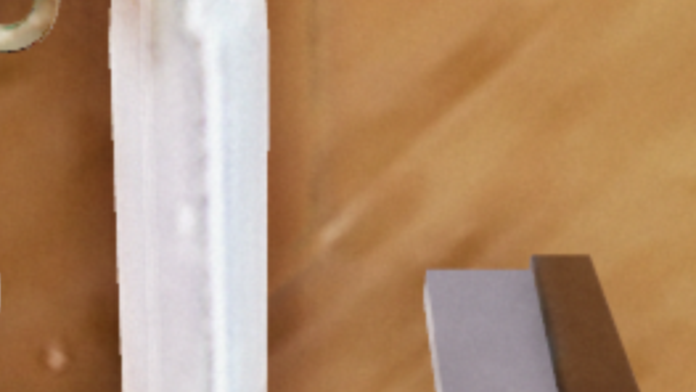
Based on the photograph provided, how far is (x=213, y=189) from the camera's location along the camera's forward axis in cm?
15.3

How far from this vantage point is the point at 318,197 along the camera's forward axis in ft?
0.551

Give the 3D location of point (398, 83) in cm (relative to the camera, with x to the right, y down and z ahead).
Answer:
(0.5, -1.0, 16.3)

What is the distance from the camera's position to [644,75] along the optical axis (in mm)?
164

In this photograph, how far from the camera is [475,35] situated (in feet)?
0.529

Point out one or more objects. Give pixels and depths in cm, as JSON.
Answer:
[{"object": "clear screwdriver", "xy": [210, 83], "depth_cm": 14.9}]

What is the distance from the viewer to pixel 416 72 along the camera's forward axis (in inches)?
6.40

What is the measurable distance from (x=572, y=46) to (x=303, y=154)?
0.027m

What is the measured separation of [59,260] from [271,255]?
0.021 metres

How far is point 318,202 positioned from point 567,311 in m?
0.051

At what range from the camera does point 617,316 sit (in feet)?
0.577

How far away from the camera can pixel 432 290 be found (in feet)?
0.407

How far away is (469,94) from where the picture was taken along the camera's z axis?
0.538 feet

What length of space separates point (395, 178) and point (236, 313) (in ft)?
0.068

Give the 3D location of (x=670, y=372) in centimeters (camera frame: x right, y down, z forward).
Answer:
(3.2, 1.8, 17.9)
